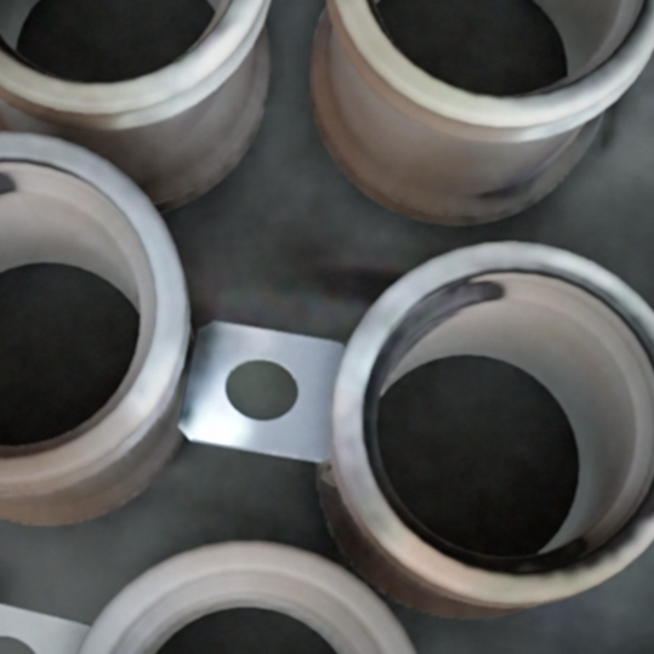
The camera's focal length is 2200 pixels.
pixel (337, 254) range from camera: 433 mm.
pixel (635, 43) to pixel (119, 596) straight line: 121 mm.
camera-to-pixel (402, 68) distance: 355 mm.
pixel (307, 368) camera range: 363 mm.
